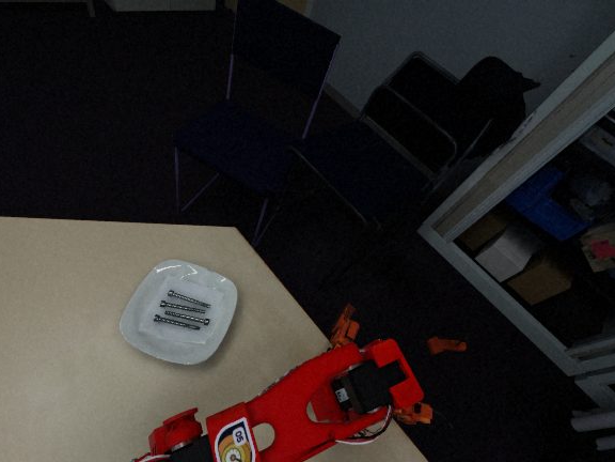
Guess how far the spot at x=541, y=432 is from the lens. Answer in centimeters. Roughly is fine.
136 cm
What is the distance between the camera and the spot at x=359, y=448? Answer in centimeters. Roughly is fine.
45 cm
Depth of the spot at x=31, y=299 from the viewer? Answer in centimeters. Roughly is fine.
43 cm
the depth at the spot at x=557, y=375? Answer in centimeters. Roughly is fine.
156 cm
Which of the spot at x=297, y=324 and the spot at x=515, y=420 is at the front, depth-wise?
the spot at x=297, y=324
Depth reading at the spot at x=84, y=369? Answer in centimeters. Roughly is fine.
40 cm
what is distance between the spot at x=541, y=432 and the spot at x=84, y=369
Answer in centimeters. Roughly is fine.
175 cm
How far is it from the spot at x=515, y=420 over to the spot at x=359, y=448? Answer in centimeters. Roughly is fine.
131 cm
